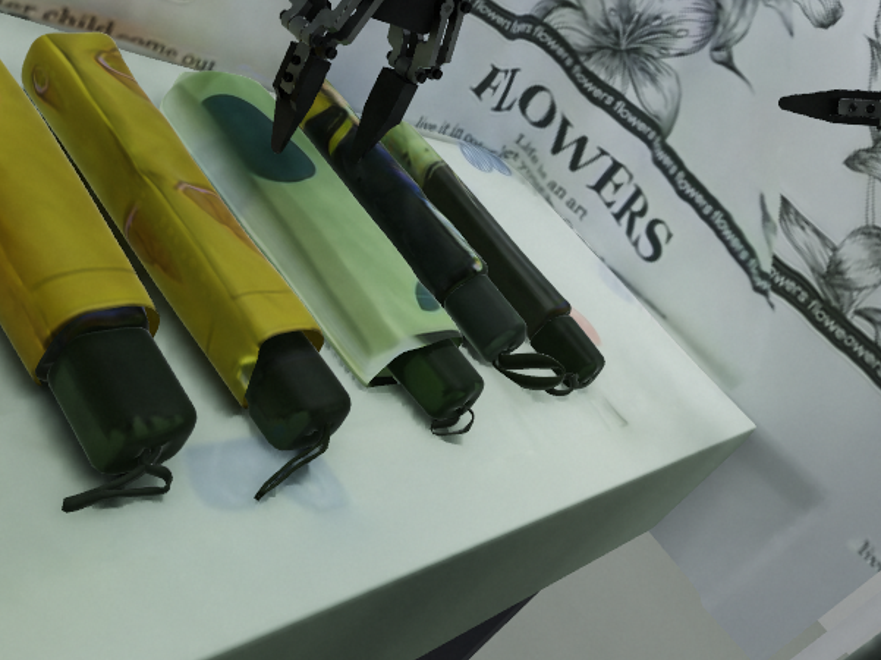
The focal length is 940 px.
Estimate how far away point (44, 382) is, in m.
0.360
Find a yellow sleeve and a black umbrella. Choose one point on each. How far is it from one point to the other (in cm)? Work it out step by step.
Yellow sleeve: at (68, 253), depth ≈ 36.0 cm
Black umbrella: at (441, 382), depth ≈ 49.3 cm
Offset in the image plane ≈ 15.2 cm
Depth offset = 49.3 - 36.0 = 13.3 cm
Total distance = sqrt(offset in the image plane^2 + depth offset^2) = sqrt(15.2^2 + 13.3^2) = 20.2 cm
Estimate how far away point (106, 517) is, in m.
0.331
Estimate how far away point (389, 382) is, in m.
0.512
